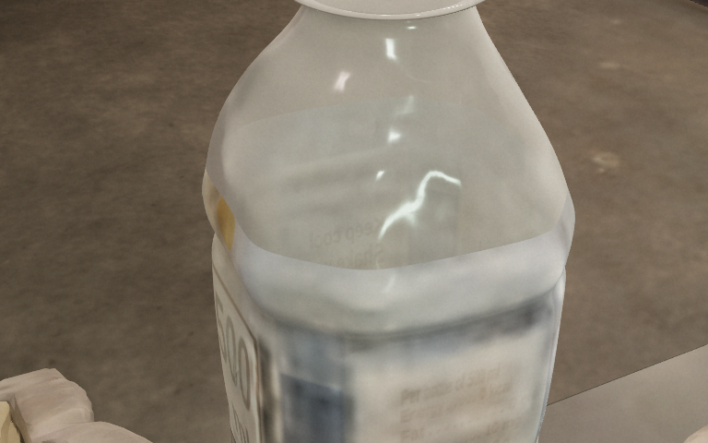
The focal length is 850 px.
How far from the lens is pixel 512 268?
13.0 centimetres

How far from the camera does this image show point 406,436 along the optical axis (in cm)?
14.1

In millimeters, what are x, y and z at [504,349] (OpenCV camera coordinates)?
(25, 21, 140)

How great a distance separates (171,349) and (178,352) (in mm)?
17

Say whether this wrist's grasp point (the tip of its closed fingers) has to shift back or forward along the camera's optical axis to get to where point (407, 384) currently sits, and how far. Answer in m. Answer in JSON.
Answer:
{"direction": "back", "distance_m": 0.041}

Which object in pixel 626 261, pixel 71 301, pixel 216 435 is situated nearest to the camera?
pixel 216 435

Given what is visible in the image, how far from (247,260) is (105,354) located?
157.3cm

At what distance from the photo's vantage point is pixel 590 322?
1695mm

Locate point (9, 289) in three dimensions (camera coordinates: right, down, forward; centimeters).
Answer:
(-72.3, 14.2, 178.9)

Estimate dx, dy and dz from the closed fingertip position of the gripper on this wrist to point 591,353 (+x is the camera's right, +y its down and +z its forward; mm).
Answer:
(441, 216, 1441)

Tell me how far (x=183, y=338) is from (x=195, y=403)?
185mm

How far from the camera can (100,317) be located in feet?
5.615

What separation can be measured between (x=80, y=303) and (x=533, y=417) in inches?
67.24

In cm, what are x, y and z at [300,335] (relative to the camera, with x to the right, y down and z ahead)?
(-0.8, 1.8, 13.2)

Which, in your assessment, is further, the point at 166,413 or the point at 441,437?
the point at 166,413

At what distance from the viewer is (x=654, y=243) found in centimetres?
193.3

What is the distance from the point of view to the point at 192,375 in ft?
5.145

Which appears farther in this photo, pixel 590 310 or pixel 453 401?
pixel 590 310

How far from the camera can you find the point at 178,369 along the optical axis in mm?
1581

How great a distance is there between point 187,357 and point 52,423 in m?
1.527

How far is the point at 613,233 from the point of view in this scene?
1.969 meters

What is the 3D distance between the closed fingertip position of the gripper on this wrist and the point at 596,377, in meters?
1.474

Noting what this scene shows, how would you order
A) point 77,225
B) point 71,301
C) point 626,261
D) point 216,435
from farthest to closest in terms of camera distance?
point 77,225
point 626,261
point 71,301
point 216,435

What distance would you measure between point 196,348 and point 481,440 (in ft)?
5.020

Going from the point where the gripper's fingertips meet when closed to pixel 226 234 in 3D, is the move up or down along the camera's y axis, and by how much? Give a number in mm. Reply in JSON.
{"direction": "up", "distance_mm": 33}

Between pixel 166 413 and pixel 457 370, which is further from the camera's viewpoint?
pixel 166 413

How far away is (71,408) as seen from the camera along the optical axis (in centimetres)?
12.6
